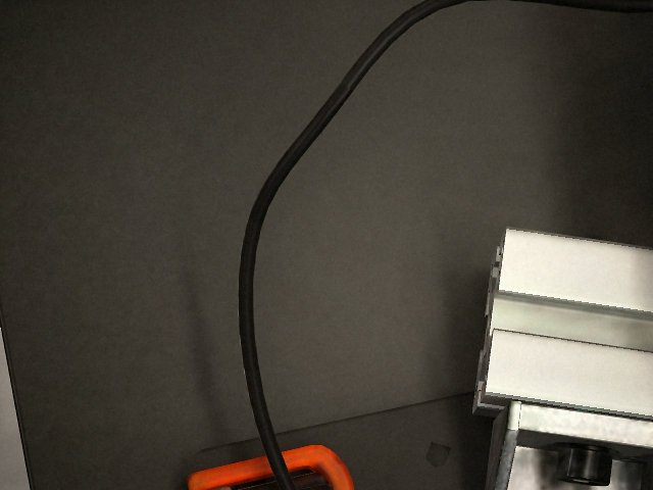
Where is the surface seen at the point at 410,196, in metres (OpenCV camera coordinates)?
(0.021, -0.012, 0.602)

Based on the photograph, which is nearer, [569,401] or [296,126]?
[569,401]

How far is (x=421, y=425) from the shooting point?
0.579 meters

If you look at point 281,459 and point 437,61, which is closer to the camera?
point 281,459

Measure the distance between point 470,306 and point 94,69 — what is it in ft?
0.371

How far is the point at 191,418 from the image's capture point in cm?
59.1

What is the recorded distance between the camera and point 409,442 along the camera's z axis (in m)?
0.579

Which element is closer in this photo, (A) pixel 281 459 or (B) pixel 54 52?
(A) pixel 281 459

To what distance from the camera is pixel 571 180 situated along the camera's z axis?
1.980 ft

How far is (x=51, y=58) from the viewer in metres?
0.607

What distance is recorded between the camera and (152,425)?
1.936 feet

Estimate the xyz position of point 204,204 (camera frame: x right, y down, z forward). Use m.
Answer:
(-0.031, -0.010, 0.601)

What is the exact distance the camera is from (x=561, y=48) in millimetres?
610

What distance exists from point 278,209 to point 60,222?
0.055 meters

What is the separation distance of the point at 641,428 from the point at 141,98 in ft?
0.514

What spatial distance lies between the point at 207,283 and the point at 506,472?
9.7cm

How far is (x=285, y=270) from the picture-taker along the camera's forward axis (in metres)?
0.598
